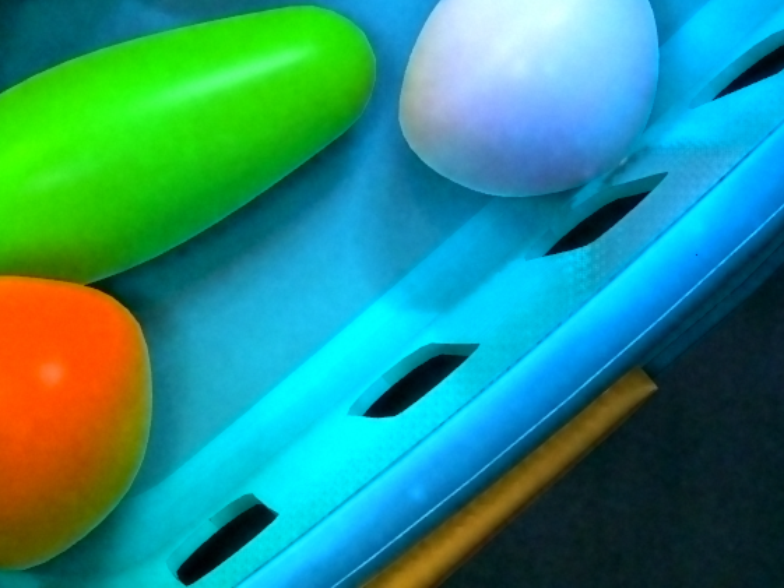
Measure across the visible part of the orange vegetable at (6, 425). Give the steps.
Real size ≈ 4.0 cm
Edges: (6, 276), (6, 569)
Size in pixels = 569 - 276 = 293 px
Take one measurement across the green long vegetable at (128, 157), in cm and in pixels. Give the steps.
Real size ≈ 3.0 cm
Edges: (84, 54), (169, 249)
Size in pixels = √((169 - 84)² + (249 - 54)²) = 213 px
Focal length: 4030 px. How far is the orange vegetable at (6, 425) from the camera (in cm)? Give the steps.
Distance = focal length · real size / size in pixels = 4030 · 4.0 / 293 = 55.0 cm
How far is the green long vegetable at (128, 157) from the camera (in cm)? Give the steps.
Distance = focal length · real size / size in pixels = 4030 · 3.0 / 213 = 56.8 cm
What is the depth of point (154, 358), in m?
0.573
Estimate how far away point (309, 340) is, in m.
0.573
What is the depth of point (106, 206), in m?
0.551
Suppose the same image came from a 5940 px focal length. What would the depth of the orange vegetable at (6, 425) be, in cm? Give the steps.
Distance = focal length · real size / size in pixels = 5940 · 4.0 / 293 = 81.1 cm
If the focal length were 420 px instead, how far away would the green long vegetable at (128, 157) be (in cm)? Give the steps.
Distance = focal length · real size / size in pixels = 420 · 3.0 / 213 = 5.9 cm
